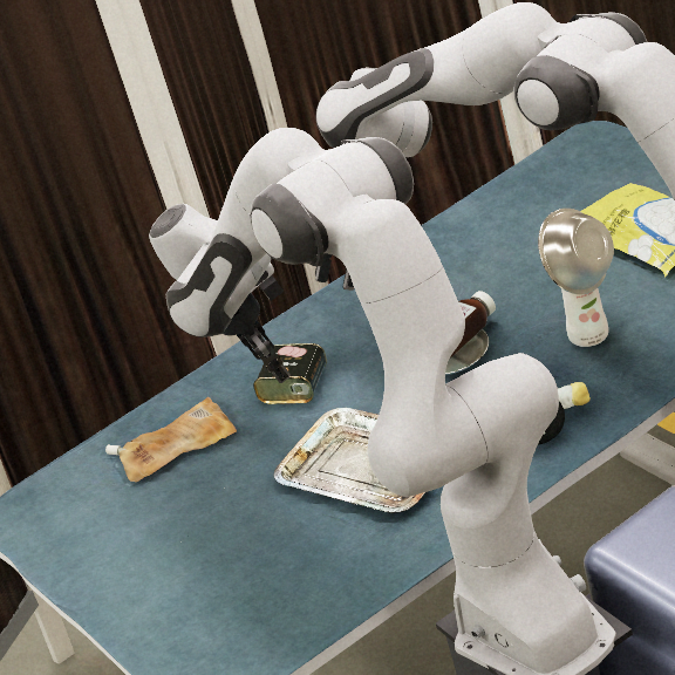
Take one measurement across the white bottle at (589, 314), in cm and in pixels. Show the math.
Real span: about 6.0 cm
Edge pixels: (566, 318), (604, 313)
Span in the image = sqrt((604 - 566)^2 + (318 - 313)^2) = 38 px
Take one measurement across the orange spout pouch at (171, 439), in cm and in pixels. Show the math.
Real span: about 18.3 cm
Edge pixels: (124, 465), (223, 413)
Span in the image = sqrt((223 - 124)^2 + (465 - 413)^2) = 112 px
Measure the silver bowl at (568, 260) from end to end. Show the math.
Real span: about 11.5 cm
Edge pixels: (559, 285), (588, 215)
Span in the image = sqrt((588 - 559)^2 + (285 - 215)^2) = 76 px
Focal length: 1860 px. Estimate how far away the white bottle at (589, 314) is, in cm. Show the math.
Distance from the camera = focal length * real span / span in the image = 1860 * 6.0 / 38 = 293.7 cm
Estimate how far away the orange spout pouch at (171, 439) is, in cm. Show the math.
Distance from the camera = focal length * real span / span in the image = 1860 * 18.3 / 112 = 303.9 cm
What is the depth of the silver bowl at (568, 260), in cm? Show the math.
Distance from the camera = focal length * real span / span in the image = 1860 * 11.5 / 76 = 281.4 cm
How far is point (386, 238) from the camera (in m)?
2.232
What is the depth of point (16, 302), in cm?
330.4
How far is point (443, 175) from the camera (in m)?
3.689
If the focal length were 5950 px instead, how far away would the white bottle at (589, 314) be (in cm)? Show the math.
Distance from the camera = focal length * real span / span in the image = 5950 * 6.0 / 38 = 939.5 cm
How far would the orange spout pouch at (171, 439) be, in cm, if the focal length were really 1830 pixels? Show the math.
Distance from the camera = focal length * real span / span in the image = 1830 * 18.3 / 112 = 299.0 cm
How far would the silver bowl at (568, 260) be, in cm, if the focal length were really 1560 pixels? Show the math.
Distance from the camera = focal length * real span / span in the image = 1560 * 11.5 / 76 = 236.1 cm
